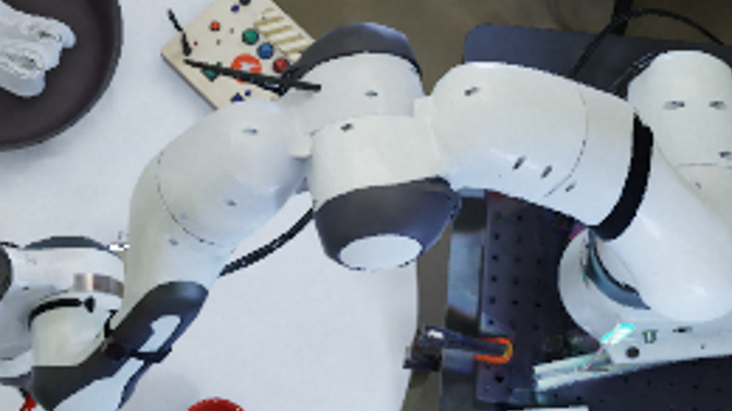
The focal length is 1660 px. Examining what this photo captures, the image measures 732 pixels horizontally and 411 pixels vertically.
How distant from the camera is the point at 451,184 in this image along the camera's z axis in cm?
139.2

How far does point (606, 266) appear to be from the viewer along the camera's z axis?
67.66 inches

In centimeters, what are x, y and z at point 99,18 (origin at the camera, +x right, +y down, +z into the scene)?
(-34.5, -24.3, 212.8)

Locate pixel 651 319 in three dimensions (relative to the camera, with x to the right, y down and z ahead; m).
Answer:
(0.299, 0.120, 1.781)

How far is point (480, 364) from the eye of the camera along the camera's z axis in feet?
6.199

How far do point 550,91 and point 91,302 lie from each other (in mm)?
504

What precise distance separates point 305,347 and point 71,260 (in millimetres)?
471

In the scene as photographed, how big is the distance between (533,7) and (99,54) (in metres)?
1.074

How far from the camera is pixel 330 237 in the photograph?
1.364 m

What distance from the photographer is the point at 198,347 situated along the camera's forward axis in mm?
2010

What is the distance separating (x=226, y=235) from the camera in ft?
4.688

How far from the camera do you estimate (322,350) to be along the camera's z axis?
201.5cm

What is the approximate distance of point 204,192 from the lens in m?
1.396

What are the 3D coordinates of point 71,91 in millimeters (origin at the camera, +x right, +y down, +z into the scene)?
(-376, -146, 2099)

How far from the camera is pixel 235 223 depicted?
1.414m
